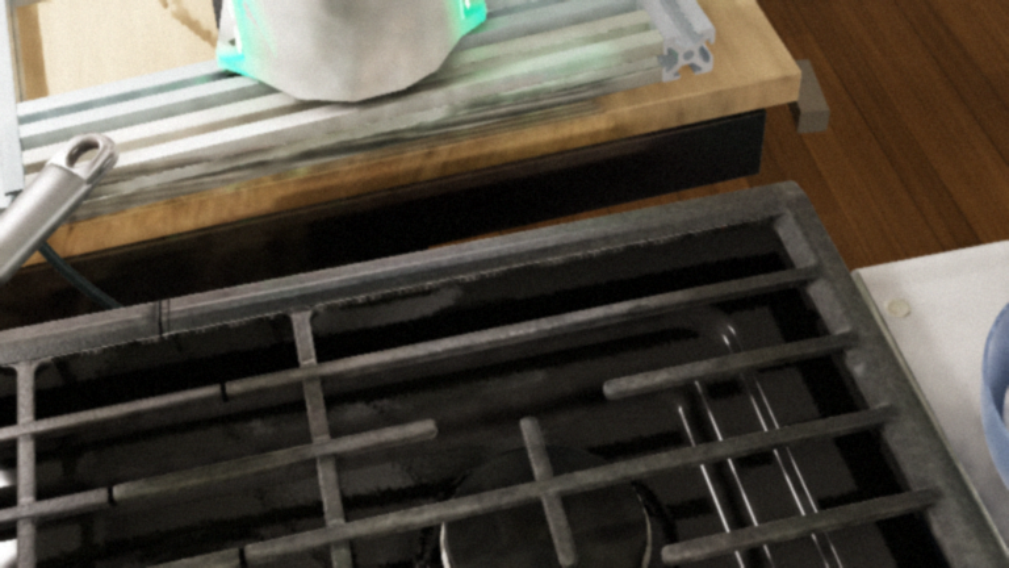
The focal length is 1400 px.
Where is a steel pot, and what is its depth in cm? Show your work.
Position in the image: (65, 193)
Opposite edges: (27, 186), (64, 220)
Span in pixels = √((64 − 27)² + (220 − 186)²) = 50 px
Physical span ≈ 2.6 cm
Distance = focal length × physical span / span in pixels = 1400 × 2.6 / 50 = 72.8 cm
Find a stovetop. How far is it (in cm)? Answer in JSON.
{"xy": [308, 301], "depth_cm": 77.0}
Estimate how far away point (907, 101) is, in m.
2.296
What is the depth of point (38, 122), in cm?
92.5
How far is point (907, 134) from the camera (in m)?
2.242
